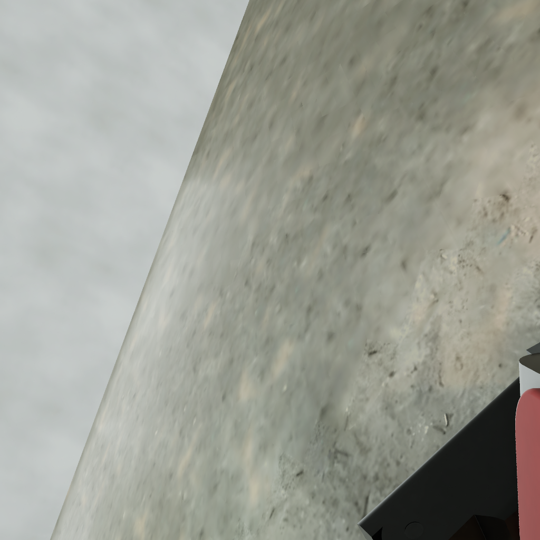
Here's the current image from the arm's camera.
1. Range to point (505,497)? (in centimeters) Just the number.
16.6
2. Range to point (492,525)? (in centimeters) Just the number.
16.5
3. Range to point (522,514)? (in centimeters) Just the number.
9.0
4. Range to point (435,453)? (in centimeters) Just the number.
19.4
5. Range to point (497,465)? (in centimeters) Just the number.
17.7
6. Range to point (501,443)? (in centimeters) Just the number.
18.4
